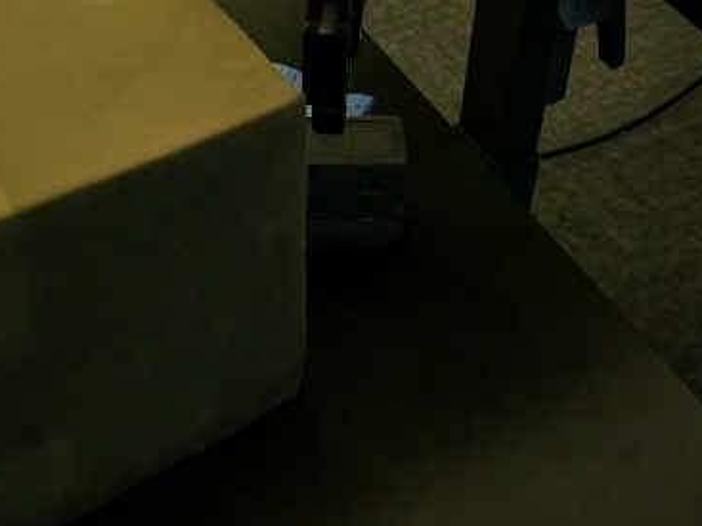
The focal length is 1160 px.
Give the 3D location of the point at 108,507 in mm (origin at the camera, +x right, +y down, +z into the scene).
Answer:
(-149, 150, 716)

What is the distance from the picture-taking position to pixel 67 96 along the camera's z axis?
575mm

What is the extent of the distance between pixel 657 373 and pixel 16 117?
46.6cm

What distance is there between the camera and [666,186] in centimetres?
198.8

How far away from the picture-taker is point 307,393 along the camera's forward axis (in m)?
0.779

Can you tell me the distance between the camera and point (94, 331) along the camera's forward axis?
0.608 metres

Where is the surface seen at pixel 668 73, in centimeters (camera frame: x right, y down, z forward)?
(60.2, -35.9, 219.7)

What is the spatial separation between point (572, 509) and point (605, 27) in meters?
0.464

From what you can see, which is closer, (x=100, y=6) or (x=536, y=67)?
(x=100, y=6)

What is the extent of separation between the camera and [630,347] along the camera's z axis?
2.677 feet

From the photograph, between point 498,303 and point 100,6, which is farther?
point 498,303

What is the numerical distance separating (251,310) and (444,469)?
17.1 centimetres

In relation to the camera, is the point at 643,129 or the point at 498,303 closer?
the point at 498,303

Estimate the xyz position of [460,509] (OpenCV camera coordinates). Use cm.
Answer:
(6.8, 15.3, 72.4)

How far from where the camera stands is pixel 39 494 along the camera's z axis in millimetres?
671

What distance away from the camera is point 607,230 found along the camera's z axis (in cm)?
191.2

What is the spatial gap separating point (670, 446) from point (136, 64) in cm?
42.3

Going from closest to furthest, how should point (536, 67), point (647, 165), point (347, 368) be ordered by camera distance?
point (347, 368), point (536, 67), point (647, 165)

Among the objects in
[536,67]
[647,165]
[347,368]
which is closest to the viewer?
[347,368]

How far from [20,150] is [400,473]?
32.7cm

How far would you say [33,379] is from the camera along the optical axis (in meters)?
0.605

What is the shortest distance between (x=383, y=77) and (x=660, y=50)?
54.60 inches

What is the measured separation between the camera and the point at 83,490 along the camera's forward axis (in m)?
0.694
